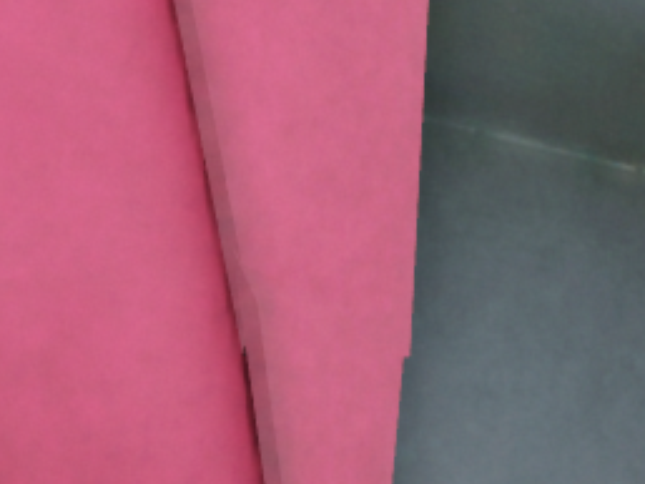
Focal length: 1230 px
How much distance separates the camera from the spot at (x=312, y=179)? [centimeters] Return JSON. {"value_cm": 15.4}
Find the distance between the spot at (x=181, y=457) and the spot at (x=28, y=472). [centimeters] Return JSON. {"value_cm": 1.8}
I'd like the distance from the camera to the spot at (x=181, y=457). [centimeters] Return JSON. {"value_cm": 15.1}
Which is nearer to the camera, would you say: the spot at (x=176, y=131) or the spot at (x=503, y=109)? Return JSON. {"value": "spot at (x=176, y=131)"}
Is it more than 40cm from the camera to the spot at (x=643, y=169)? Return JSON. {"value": false}
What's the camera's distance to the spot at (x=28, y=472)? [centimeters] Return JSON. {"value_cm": 14.2}
